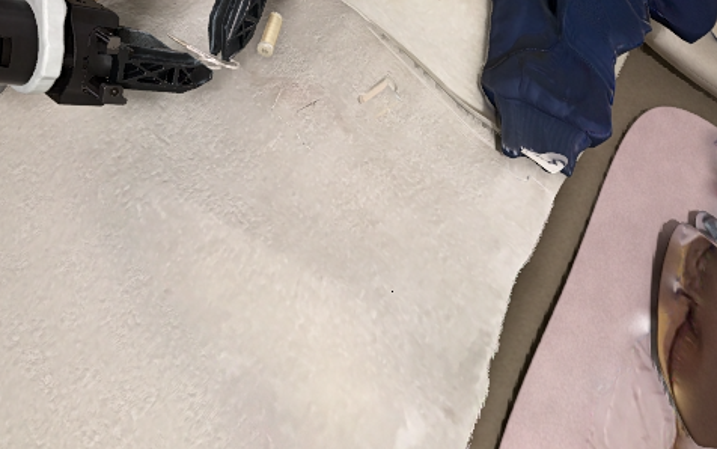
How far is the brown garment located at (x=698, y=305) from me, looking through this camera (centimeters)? The camera's distance to the brown garment located at (x=698, y=305) comes out to 88.6cm.
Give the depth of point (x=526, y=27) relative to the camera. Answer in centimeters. Point (x=526, y=27) appears at a camera distance of 68.0cm.
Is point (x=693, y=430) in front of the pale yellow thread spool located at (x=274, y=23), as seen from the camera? No.
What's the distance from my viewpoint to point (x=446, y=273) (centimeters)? From the lens, point (x=446, y=273) is about 56.0cm away.
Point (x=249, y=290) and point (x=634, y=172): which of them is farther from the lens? When point (x=249, y=290) and point (x=634, y=172) are compared by camera distance, the farther is point (x=634, y=172).
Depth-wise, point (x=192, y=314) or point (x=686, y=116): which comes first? Of point (x=686, y=116) and point (x=192, y=314), the one nearer the lens is point (x=192, y=314).
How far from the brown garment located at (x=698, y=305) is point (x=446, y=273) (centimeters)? The actual distance between point (x=446, y=273) and the brown garment located at (x=698, y=305) is close to 58.7cm.
